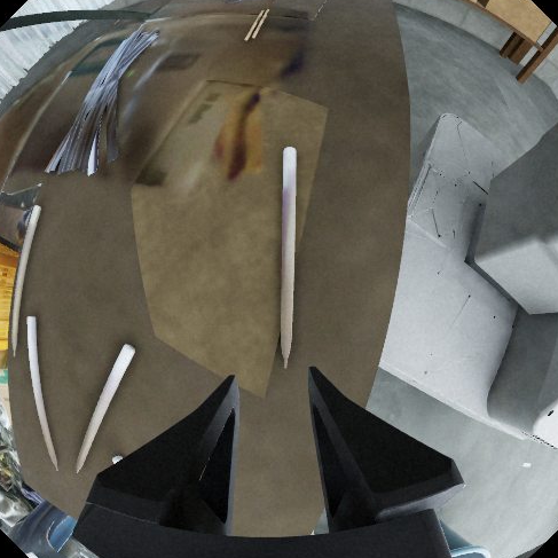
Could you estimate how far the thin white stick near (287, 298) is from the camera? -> From the lens, the thin white stick near (287, 298) is about 20 cm away.
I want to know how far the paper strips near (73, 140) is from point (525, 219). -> In the real scene, the paper strips near (73, 140) and point (525, 219) are separated by 57 cm, point to point.
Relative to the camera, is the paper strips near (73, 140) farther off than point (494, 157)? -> No.
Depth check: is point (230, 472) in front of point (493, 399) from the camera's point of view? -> Yes.
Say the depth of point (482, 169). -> In camera coordinates, point (482, 169) has a depth of 34 cm.
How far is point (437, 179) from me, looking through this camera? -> In this image, the depth of point (437, 179) is roughly 34 cm.
